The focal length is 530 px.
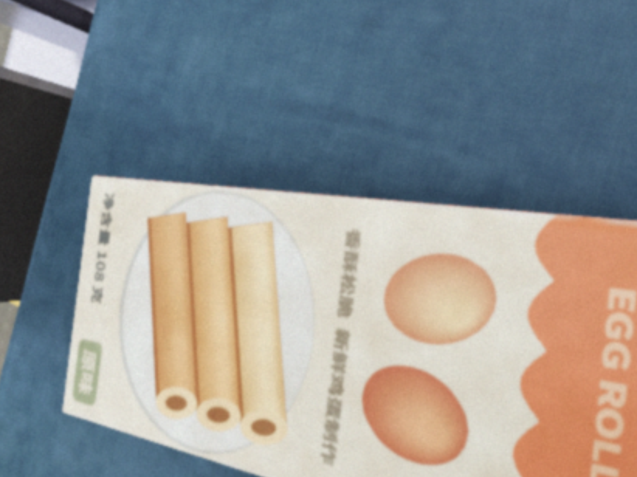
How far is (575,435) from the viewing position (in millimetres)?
127

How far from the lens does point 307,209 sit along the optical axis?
15.6 cm

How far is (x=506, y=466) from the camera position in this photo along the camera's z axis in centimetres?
13.3

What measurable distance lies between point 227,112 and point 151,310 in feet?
0.32

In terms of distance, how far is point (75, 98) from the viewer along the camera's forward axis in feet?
0.90

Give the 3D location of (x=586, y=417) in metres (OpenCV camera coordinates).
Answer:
(0.064, 0.042, 0.125)

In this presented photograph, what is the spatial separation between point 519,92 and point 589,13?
0.112 ft

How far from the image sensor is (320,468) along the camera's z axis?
15.5 cm

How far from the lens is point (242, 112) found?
0.756 feet

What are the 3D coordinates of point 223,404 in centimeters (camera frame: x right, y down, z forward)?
(-2.8, 5.0, 16.8)

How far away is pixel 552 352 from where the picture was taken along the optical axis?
0.421 feet

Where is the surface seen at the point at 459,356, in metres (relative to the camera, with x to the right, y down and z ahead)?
(0.037, 0.030, 0.138)

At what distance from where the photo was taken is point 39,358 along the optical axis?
0.28 m

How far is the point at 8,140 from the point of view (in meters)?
0.32
